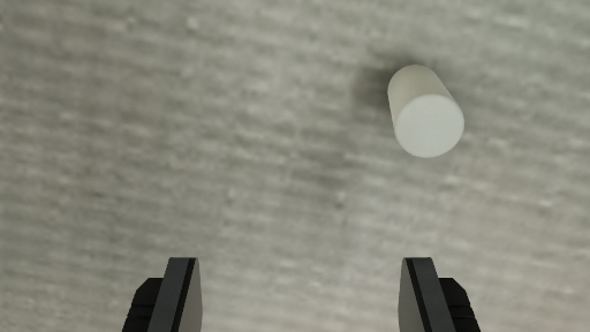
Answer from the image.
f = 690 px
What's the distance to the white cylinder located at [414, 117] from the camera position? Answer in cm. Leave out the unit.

18.8

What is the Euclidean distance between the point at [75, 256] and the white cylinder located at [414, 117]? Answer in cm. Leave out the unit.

13.2

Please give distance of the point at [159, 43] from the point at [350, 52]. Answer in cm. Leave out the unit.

5.8

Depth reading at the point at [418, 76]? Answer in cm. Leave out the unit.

20.0

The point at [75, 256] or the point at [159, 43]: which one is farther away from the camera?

point at [75, 256]

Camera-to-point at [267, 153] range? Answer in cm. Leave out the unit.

22.6

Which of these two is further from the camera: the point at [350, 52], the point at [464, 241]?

point at [464, 241]

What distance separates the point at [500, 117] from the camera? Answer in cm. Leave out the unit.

22.0

